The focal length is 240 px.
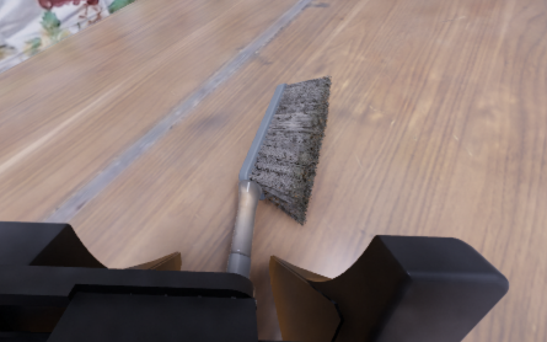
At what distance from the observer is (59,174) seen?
19.2cm

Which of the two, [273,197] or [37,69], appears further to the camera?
[37,69]

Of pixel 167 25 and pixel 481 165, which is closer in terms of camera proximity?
pixel 481 165

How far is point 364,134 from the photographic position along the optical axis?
9.90 inches

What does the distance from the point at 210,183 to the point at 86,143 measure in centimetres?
14.4

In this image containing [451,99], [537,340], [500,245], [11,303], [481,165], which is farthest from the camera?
[451,99]

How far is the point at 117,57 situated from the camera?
288 millimetres

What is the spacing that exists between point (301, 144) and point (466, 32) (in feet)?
1.048

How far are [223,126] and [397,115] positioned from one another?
178 millimetres

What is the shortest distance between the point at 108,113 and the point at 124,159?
73mm

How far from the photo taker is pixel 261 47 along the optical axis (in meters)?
0.318

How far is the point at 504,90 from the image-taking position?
0.300 meters

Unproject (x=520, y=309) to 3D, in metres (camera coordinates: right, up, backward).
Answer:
(0.147, -0.084, -0.187)

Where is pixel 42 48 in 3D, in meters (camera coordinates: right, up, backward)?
(-0.356, 0.188, -0.290)

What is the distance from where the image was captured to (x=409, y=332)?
60 mm

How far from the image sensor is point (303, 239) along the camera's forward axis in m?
0.191

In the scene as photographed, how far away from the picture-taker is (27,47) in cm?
27.1
